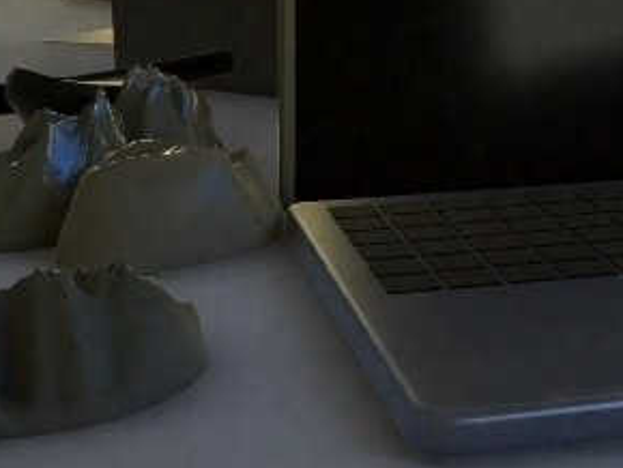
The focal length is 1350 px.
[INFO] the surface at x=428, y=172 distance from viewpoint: 22.4 inches
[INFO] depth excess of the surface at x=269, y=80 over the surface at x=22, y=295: 16.8 inches
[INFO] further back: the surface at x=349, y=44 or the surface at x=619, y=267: the surface at x=349, y=44
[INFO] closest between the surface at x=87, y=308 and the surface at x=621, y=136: the surface at x=87, y=308
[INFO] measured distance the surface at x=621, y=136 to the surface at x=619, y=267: 5.3 inches
